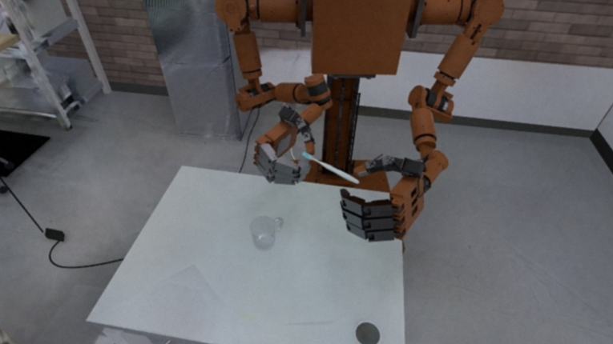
The depth at the clear cup near x=260, y=234 is 45.2 inches.
The surface at x=237, y=17 has a depth from the camera of 44.7 inches.
The surface at x=317, y=58 and the surface at x=410, y=165 differ in depth, and the closer of them is the surface at x=410, y=165.
